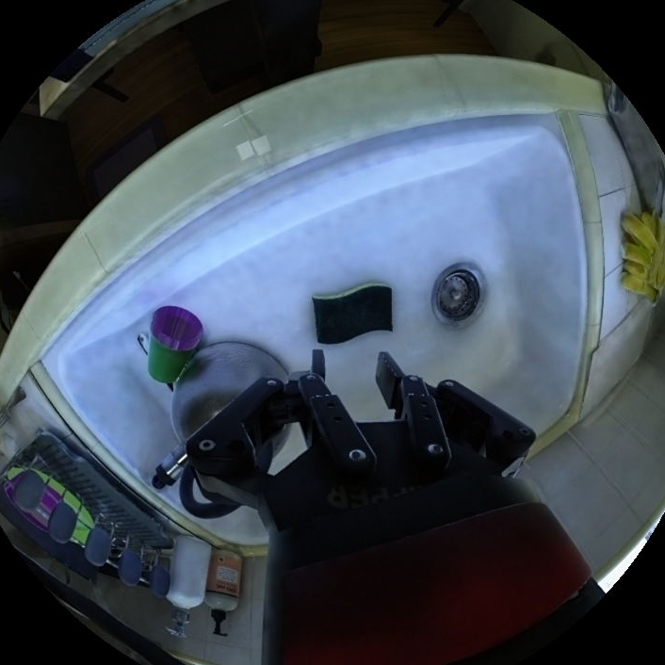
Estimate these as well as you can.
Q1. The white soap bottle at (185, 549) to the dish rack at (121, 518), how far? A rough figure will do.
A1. 12 cm.

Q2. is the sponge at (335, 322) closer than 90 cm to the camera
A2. Yes.

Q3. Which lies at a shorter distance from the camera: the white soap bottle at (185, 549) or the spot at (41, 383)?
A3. The spot at (41, 383).

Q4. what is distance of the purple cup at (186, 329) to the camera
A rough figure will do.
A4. 36 cm.

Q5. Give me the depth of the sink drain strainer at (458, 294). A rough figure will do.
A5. 40 cm.

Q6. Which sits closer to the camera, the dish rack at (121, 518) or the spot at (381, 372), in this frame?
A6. The spot at (381, 372).

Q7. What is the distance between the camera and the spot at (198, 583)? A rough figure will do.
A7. 25 cm.

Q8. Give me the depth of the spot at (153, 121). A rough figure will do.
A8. 71 cm.

